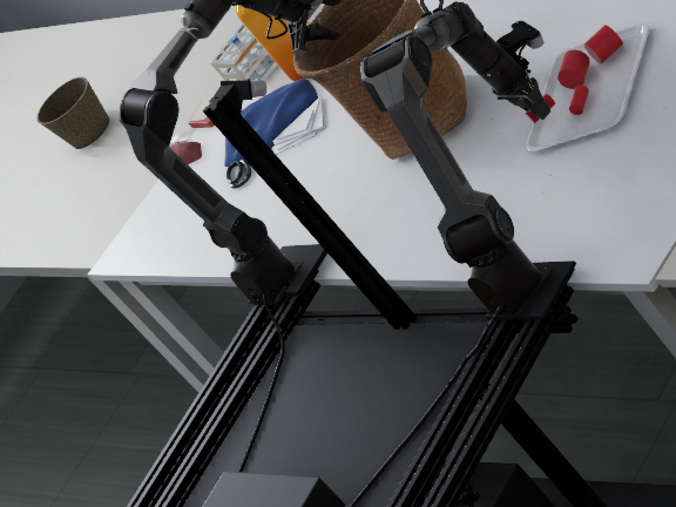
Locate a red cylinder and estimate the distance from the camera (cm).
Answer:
(606, 45), 387.8 cm

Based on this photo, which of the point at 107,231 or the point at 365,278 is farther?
the point at 107,231

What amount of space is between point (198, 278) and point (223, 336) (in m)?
1.344

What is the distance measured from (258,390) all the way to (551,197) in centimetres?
59.7

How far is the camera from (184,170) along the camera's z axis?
385.9 cm

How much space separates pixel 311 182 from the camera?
423.9cm

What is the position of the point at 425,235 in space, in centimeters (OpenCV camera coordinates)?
(14.7, -3.1, 387.7)

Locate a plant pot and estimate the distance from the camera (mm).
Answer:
[72, 120], 4895 mm

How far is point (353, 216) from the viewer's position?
159.95 inches

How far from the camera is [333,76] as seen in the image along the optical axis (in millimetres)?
3970

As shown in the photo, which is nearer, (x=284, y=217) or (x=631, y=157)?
(x=631, y=157)

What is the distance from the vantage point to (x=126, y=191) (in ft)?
15.382

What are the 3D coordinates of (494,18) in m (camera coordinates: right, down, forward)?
(0.289, -0.433, 4.248)

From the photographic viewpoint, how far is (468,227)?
3.482m

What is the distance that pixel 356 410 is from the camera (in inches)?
144.46

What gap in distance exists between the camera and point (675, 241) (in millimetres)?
3443

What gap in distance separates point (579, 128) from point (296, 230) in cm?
60.7

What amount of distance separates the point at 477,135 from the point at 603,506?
70.6 centimetres

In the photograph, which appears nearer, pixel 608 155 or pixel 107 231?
pixel 608 155
